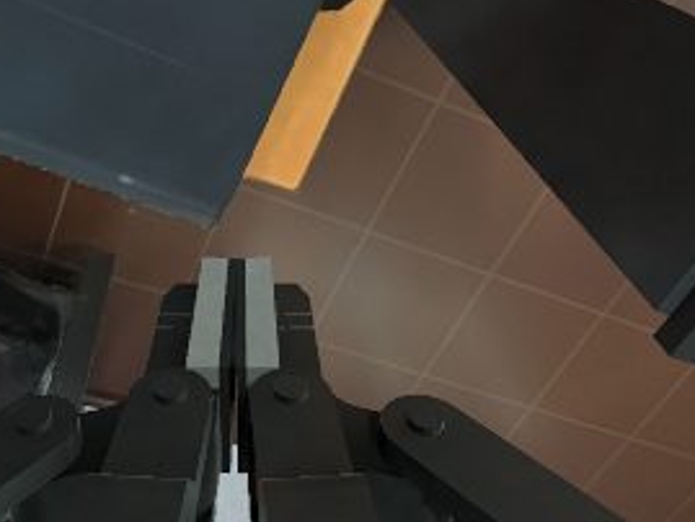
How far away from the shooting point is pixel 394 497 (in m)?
0.10

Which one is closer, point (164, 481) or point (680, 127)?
point (164, 481)

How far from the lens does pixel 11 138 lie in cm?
22.2

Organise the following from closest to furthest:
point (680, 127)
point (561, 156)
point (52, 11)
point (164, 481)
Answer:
point (164, 481)
point (52, 11)
point (680, 127)
point (561, 156)

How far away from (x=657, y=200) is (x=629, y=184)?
0.03 meters

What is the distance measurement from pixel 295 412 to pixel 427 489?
0.02m

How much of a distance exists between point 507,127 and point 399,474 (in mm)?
562

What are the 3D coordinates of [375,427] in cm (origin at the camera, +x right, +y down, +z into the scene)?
(0.4, 2.4, 10.7)

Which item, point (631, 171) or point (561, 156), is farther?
point (561, 156)

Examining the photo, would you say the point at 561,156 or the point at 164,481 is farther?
the point at 561,156

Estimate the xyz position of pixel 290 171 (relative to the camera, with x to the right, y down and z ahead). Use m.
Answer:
(-0.037, -0.056, 0.453)

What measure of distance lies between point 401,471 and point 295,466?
15 mm

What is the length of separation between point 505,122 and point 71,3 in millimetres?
483

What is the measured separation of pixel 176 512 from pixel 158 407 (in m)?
0.02

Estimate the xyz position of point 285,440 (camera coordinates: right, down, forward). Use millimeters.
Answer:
(-8, 24, 96)

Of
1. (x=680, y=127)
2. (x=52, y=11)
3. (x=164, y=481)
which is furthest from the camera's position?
(x=680, y=127)

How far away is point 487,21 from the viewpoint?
72.2 centimetres

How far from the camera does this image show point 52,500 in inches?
3.71

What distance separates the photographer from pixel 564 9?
1.973 ft

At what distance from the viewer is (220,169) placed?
0.785ft

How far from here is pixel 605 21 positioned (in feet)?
1.79

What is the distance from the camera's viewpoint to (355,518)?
0.08 metres

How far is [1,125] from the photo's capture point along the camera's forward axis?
21.9 centimetres
